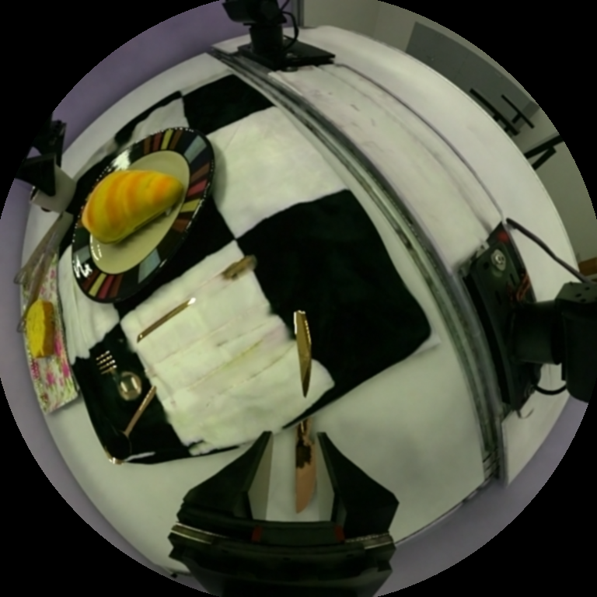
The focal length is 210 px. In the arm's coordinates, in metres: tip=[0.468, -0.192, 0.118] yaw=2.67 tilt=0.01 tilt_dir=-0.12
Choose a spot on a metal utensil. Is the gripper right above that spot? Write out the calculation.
Metal utensil: at (141, 335)
Going straight down, the gripper lands at: (295, 427)
Offset right in the picture ≈ -0.147 m
Offset up in the picture ≈ 0.073 m
Picture right, in the arm's axes = (cos(yaw), sin(yaw)) = (cos(2.67), sin(2.67)) = (-0.891, 0.454)
Picture up, in the arm's axes = (-sin(yaw), cos(yaw)) = (-0.454, -0.891)
Move = offset right × picture right + offset up × picture up = -0.147 × (-0.891, 0.454) + 0.073 × (-0.454, -0.891) = (0.098, -0.132) m
Target = tip + move = (0.468, -0.192) + (0.098, -0.132) = (0.566, -0.324) m
Length of the move = √(0.098² + (-0.132)²) = 0.164 m
Lined up (within 0.02 m)? 0.164 ≥ 0.02, so no
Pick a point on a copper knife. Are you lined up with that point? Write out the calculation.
Copper knife: at (302, 462)
Going straight down, the gripper lands at: (295, 427)
Offset right in the picture ≈ 0.006 m
Offset up in the picture ≈ -0.038 m
Picture right, in the arm's axes = (cos(yaw), sin(yaw)) = (cos(2.67), sin(2.67)) = (-0.891, 0.454)
Picture up, in the arm's axes = (-sin(yaw), cos(yaw)) = (-0.454, -0.891)
Move = offset right × picture right + offset up × picture up = 0.006 × (-0.891, 0.454) + (-0.038) × (-0.454, -0.891) = (0.012, 0.037) m
Target = tip + move = (0.468, -0.192) + (0.012, 0.037) = (0.480, -0.155) m
Length of the move = √(0.012² + 0.037²) = 0.039 m
Lined up (within 0.02 m)? 0.039 ≥ 0.02, so no
